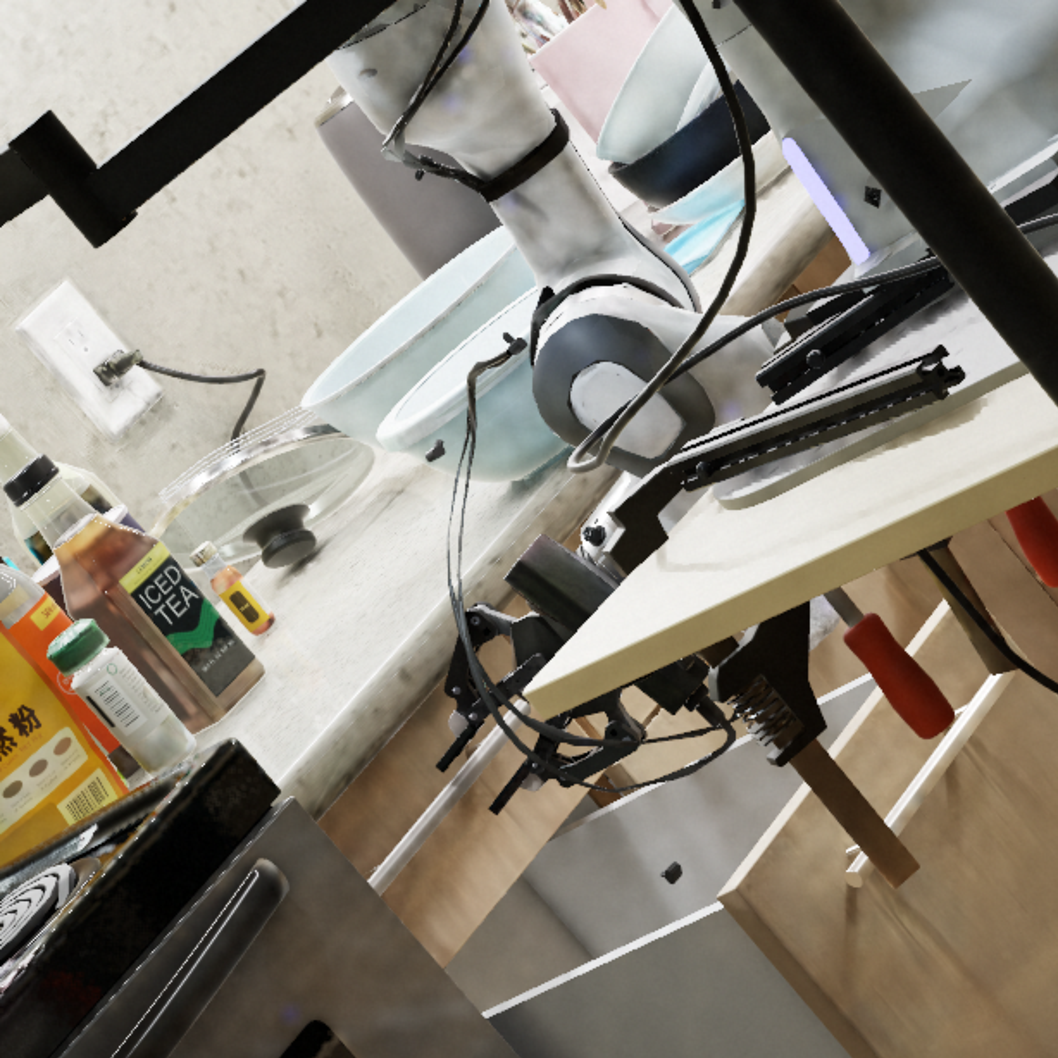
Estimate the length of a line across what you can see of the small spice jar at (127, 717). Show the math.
Real size ~ 4.0 cm
Endpoints: (111, 732), (156, 693)
Size in the image = sqrt((156 - 111)**2 + (732 - 693)**2) = 60 px
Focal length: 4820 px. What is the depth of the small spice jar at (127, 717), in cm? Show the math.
Distance = focal length * real size / size in the image = 4820 * 4.0 / 60 = 321.3 cm
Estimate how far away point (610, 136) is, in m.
3.58
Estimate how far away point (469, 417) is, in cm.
304.1
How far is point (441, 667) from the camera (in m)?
3.06
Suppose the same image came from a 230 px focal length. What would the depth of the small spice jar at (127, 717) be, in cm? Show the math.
Distance = focal length * real size / size in the image = 230 * 4.0 / 60 = 15.3 cm
